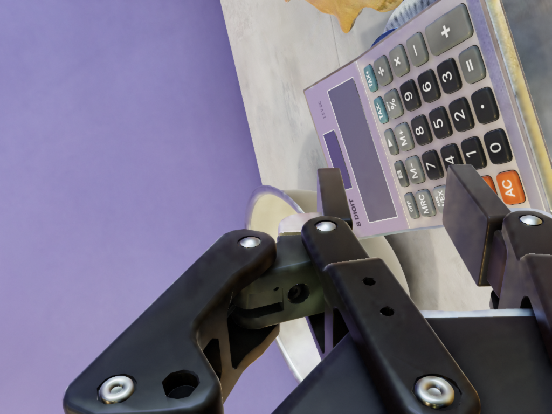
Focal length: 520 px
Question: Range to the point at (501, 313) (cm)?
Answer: 9.7 cm

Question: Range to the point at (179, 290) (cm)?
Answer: 10.3 cm

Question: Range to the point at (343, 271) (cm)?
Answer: 9.9 cm

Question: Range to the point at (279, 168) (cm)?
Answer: 56.1 cm

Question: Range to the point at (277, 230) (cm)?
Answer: 48.1 cm

